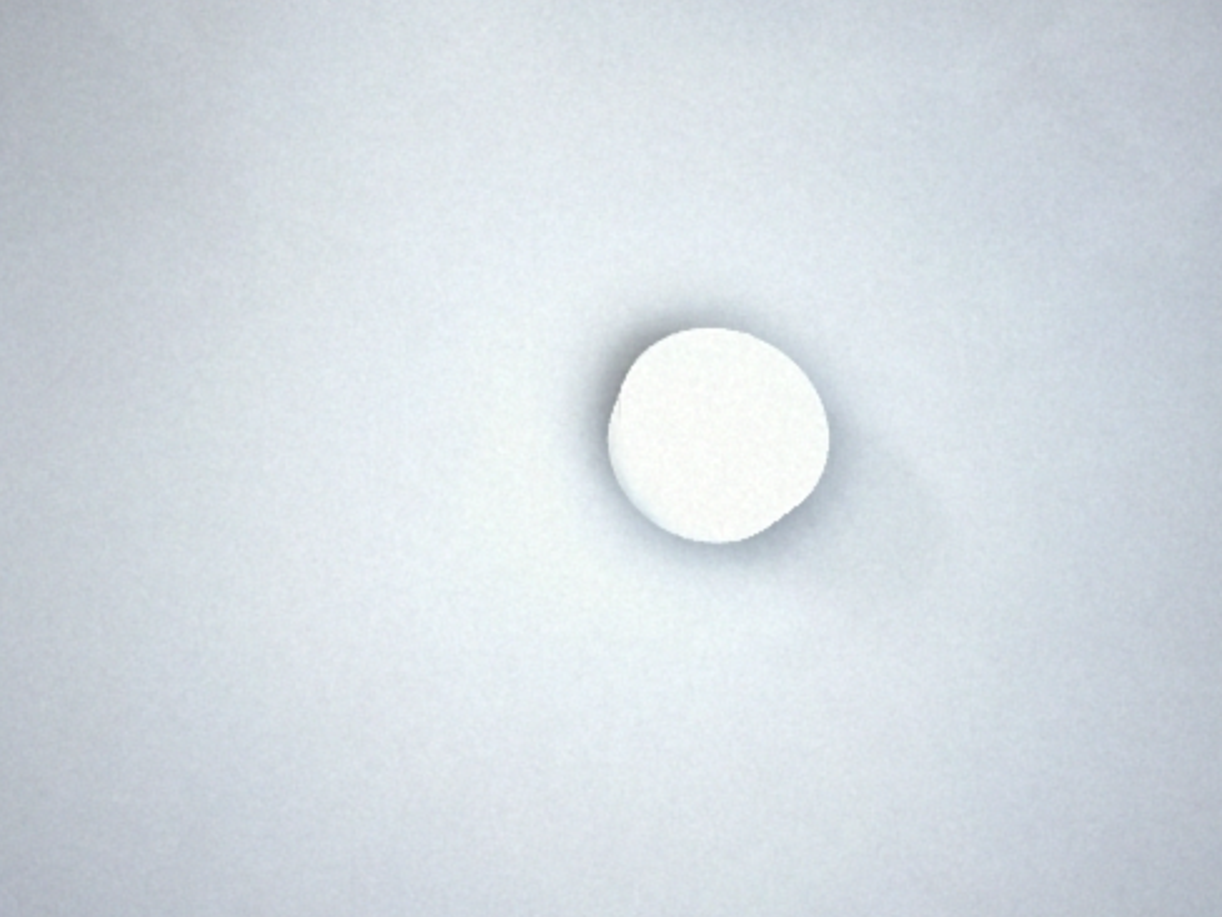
the small white disc at [709, 424] span across:
1.1in
depth reading for the small white disc at [709, 424]:
3.0in
